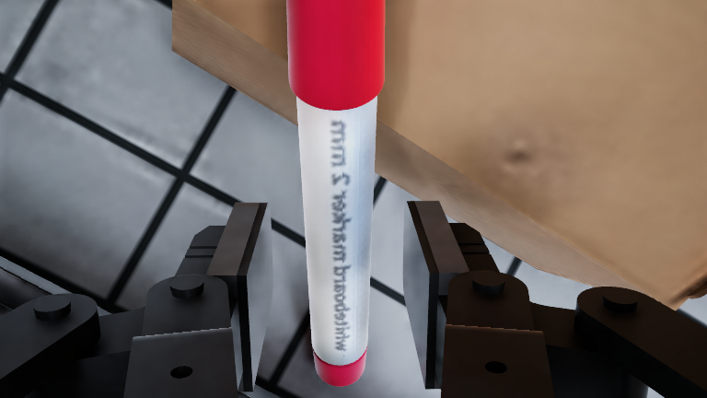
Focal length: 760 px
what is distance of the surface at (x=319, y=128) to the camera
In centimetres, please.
13.1 centimetres
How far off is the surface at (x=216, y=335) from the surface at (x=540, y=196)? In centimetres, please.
8.1 centimetres
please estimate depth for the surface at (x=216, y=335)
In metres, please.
0.093 metres
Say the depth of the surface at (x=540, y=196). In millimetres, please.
151 millimetres
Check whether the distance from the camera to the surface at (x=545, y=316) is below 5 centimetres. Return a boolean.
false
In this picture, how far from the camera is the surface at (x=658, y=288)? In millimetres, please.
162 millimetres
